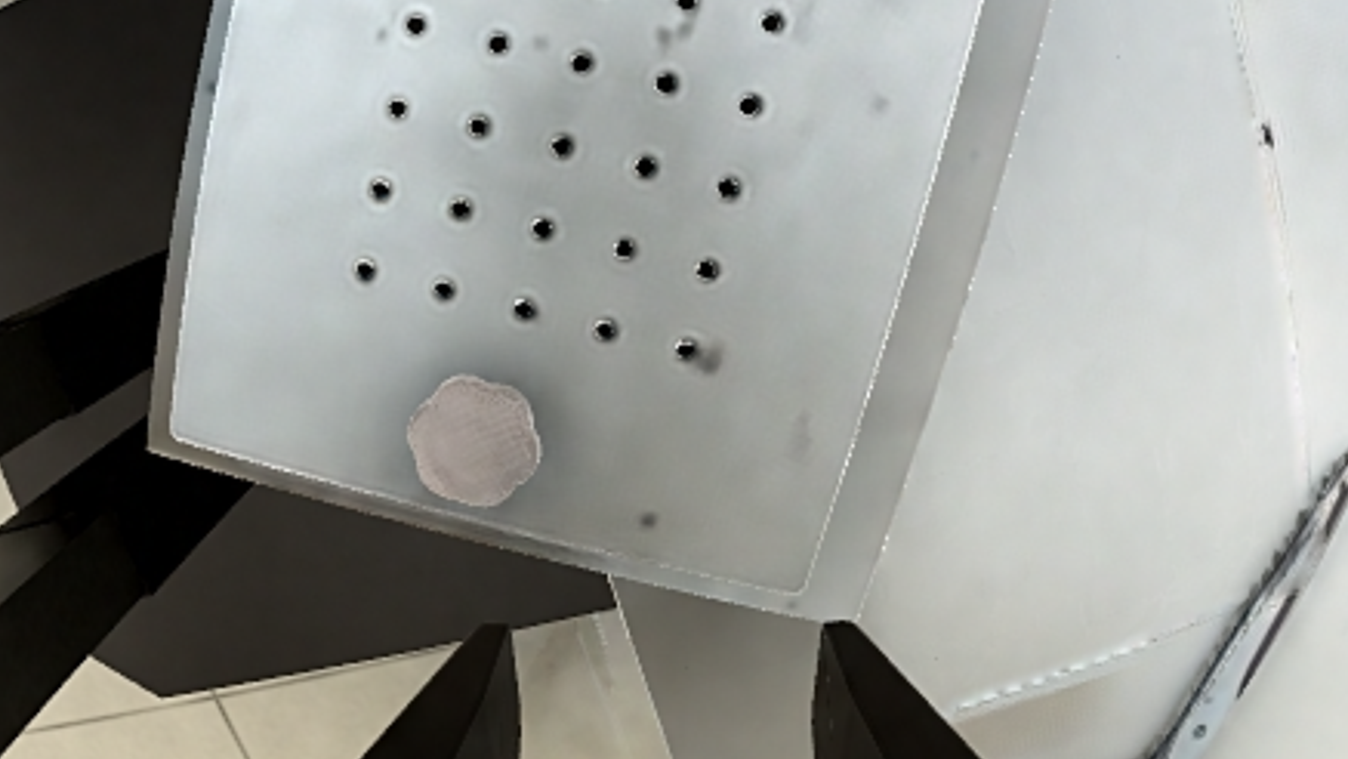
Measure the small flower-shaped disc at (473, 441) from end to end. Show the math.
True size ≈ 1.6 cm
Endpoints: (407, 441), (539, 441)
Size in pixels = 539 − 407 = 132 px
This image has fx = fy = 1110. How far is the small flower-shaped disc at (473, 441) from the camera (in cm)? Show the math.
Depth = focal length × true size / size in pixels = 1110 × 1.6 / 132 = 13.5 cm
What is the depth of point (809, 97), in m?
0.123
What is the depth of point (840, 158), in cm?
12.5
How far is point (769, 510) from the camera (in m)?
0.137
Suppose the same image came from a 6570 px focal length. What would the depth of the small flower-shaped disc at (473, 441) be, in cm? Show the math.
Depth = focal length × true size / size in pixels = 6570 × 1.6 / 132 = 79.6 cm
